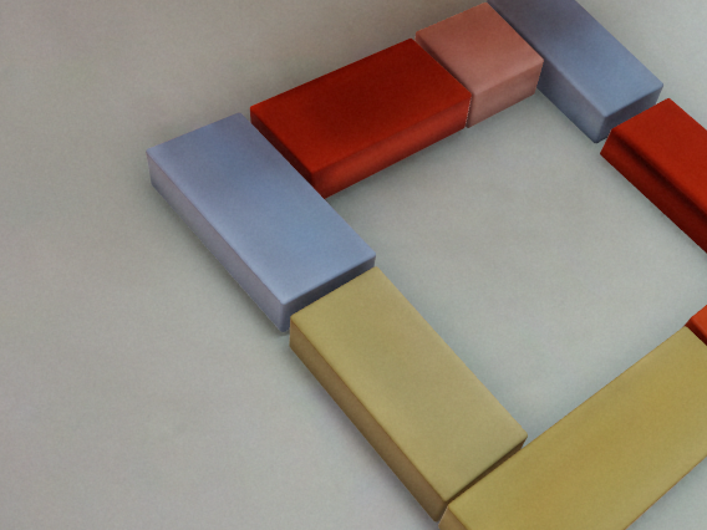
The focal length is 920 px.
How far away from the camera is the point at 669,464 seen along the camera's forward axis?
0.20m

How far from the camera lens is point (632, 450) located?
206mm

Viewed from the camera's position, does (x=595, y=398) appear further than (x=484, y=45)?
No

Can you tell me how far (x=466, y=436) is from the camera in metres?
0.21

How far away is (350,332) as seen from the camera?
21.9cm

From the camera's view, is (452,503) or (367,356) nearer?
(452,503)

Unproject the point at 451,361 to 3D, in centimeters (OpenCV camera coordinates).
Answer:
(2.3, 2.3, 21.7)

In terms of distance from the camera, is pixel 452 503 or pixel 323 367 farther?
pixel 323 367

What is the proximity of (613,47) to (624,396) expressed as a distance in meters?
0.13

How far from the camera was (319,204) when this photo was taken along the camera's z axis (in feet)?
0.79

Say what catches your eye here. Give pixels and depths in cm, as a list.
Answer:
- yellow-tan block (364,331): 22.0 cm
- red block (418,95): 26.4 cm
- blue block (288,223): 23.5 cm

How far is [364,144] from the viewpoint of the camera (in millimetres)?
252

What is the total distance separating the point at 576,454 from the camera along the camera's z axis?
0.671 feet

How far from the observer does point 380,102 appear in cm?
26.1

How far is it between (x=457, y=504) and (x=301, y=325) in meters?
0.06

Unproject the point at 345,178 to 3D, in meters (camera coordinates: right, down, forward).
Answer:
(-0.002, -0.024, 0.257)

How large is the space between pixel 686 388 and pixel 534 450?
0.04 metres
